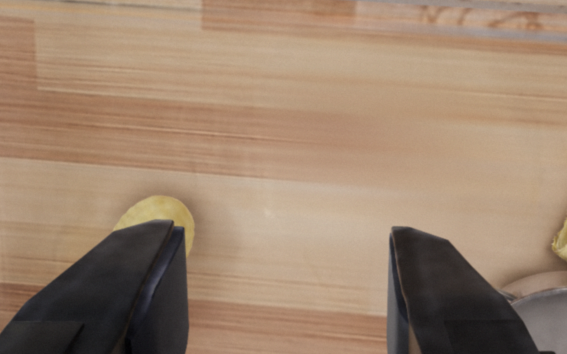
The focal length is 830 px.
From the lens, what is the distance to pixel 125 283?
12.6 cm

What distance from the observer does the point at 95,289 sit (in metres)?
0.125

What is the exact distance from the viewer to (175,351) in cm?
14.0

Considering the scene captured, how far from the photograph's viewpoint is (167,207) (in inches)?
13.46

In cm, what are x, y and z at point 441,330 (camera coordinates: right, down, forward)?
(2.1, 2.0, 10.9)

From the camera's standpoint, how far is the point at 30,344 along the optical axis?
109 mm

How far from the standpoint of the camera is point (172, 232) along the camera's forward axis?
14.9 centimetres

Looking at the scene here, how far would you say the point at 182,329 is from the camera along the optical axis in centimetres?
14.8

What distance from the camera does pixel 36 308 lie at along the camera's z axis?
4.71 inches

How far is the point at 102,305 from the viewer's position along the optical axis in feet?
0.394
